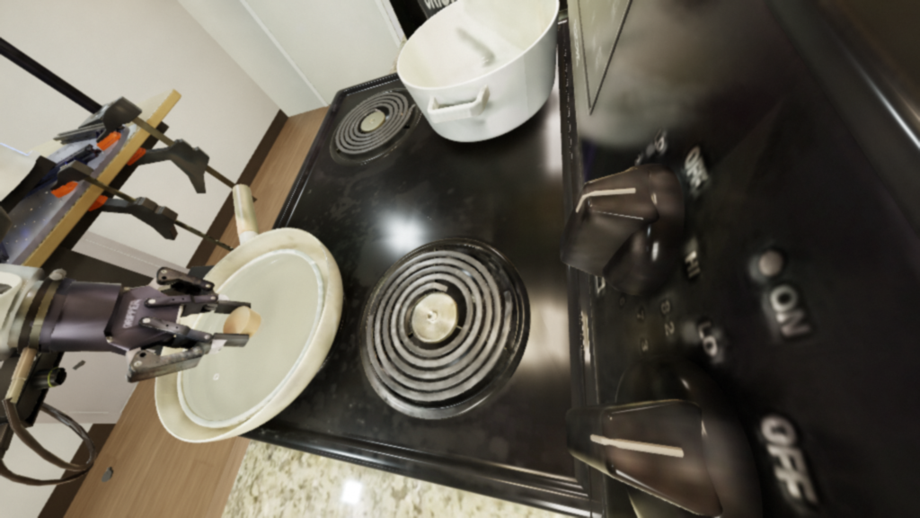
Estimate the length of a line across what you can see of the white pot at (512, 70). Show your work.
True size ≈ 24.4 cm
Endpoints: (397, 71), (556, 71)
Apparent size = 556 − 397 = 159 px
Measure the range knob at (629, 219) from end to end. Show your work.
True size ≈ 4.7 cm
Endpoints: (604, 279), (654, 163)
Apparent size = √((654 − 604)² + (279 − 163)²) = 126 px
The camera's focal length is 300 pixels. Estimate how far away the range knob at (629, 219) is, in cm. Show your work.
Depth = focal length × true size ÷ apparent size = 300 × 4.7 ÷ 126 = 11.2 cm
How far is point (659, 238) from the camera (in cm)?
9.4
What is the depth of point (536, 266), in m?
0.359
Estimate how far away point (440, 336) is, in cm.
34.7
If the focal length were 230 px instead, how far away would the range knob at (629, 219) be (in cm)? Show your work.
Depth = focal length × true size ÷ apparent size = 230 × 4.7 ÷ 126 = 8.6 cm
